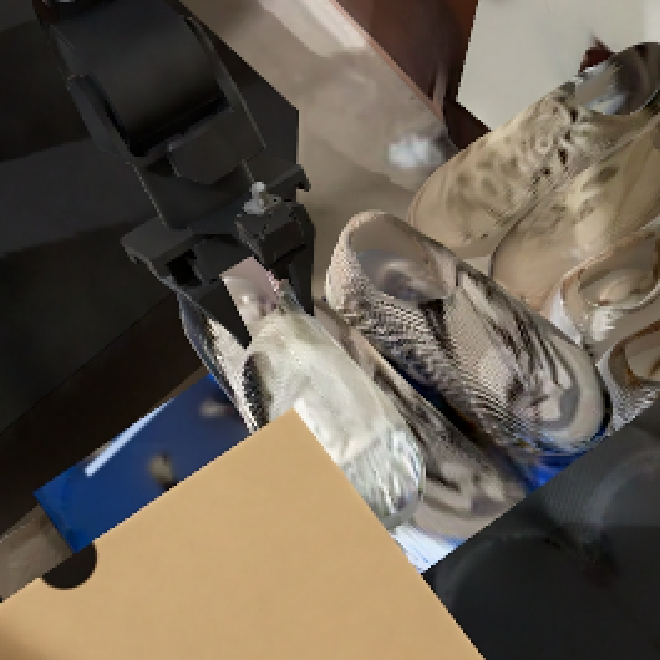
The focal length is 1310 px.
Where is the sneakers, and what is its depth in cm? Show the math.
Position in the image: (424, 287)
Edges: (434, 385), (505, 291)
Span in the image = √((505 - 434)² + (385 - 291)²) = 118 px
Actual span ≈ 8.8 cm
Distance = focal length · actual span / span in the image = 1310 · 8.8 / 118 = 97.7 cm
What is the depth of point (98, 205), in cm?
118.0
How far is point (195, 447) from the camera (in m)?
0.94
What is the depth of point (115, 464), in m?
0.93
